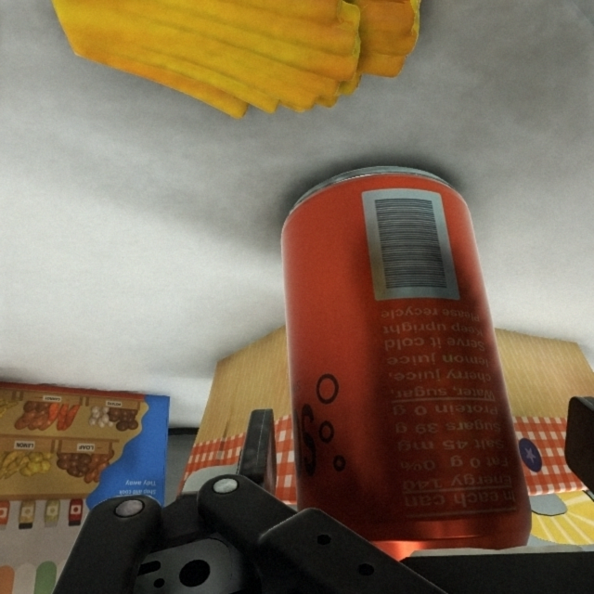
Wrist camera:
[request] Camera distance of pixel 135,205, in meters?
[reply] 0.177 meters.
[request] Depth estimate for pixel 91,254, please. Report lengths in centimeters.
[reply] 21.0 centimeters.
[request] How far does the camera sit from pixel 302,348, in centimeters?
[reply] 15.3 centimeters.
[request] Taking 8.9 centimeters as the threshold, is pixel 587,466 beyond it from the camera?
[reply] Yep.
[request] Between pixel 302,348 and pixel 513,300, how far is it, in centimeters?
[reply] 17.9 centimeters.
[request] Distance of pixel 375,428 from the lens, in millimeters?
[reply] 130 millimeters.
